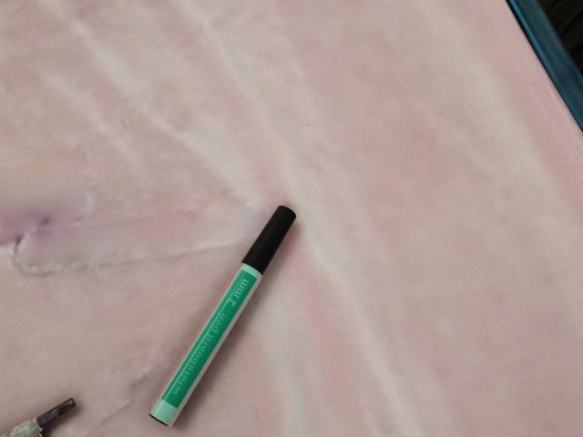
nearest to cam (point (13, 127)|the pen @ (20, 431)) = pen @ (20, 431)
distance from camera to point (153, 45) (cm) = 41
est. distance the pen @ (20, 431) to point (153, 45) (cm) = 26
